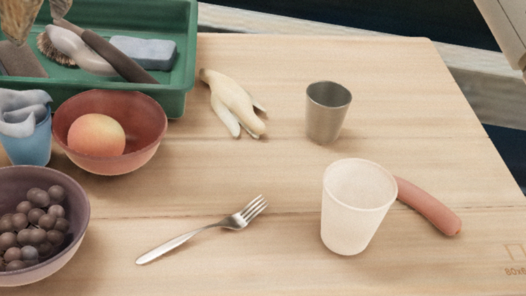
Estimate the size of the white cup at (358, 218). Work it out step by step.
Physical span ≈ 11.6 cm
Edges: (357, 253), (360, 158)
Apparent span = √((360 - 357)² + (253 - 158)²) = 95 px
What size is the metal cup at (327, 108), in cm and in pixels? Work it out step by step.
Physical span ≈ 9.2 cm
Edges: (324, 143), (330, 80)
Apparent span = √((330 - 324)² + (143 - 80)²) = 63 px
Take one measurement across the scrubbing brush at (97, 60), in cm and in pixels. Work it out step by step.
Physical span ≈ 5.6 cm
Edges: (92, 74), (107, 40)
Apparent span = √((107 - 92)² + (74 - 40)²) = 37 px
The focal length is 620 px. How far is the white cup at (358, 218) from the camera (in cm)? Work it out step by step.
Distance = focal length · physical span / apparent span = 620 · 11.6 / 95 = 75.7 cm
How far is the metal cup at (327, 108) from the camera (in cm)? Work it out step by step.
Distance = focal length · physical span / apparent span = 620 · 9.2 / 63 = 90.5 cm
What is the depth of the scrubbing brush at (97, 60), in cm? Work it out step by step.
Distance = focal length · physical span / apparent span = 620 · 5.6 / 37 = 93.8 cm
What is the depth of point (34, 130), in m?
0.747
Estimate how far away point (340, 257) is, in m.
0.754
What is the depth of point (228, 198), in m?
0.809
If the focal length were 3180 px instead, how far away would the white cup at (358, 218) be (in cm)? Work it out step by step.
Distance = focal length · physical span / apparent span = 3180 · 11.6 / 95 = 388.3 cm
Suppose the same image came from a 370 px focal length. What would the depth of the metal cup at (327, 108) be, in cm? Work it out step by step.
Distance = focal length · physical span / apparent span = 370 · 9.2 / 63 = 54.0 cm
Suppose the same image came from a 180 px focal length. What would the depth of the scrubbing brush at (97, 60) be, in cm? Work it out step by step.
Distance = focal length · physical span / apparent span = 180 · 5.6 / 37 = 27.2 cm
